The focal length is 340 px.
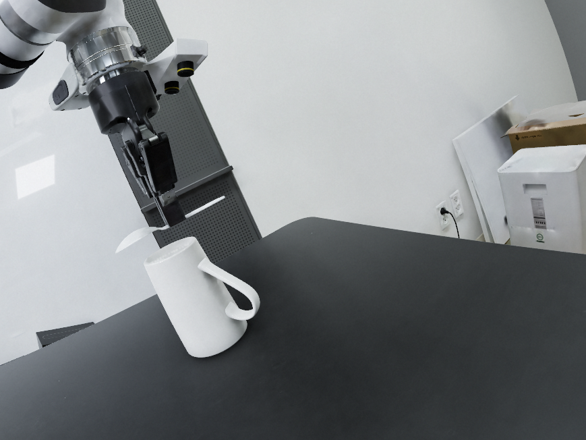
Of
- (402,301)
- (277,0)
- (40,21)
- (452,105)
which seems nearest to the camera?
(40,21)

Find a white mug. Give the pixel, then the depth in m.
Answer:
[201,288], 0.361 m

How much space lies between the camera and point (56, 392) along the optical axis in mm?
367

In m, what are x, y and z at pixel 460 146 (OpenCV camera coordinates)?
(0.784, -0.317, 1.432)

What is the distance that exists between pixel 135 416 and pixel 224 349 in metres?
0.129

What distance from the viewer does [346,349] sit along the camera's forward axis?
11.97 inches

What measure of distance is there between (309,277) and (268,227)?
2.257 ft

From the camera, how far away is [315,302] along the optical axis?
40.6 cm

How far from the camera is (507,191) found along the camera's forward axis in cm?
110.7

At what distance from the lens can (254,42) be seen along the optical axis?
1060 mm

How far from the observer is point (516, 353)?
205 millimetres

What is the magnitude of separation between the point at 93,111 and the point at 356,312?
359 millimetres

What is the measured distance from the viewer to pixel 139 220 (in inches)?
38.56

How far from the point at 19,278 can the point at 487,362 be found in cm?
118.7

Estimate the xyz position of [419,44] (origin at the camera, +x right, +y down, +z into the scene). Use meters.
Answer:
(0.609, -0.784, 1.360)

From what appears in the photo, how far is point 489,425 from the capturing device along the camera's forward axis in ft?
0.546

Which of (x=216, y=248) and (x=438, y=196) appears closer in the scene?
(x=216, y=248)

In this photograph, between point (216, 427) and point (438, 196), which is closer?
point (216, 427)
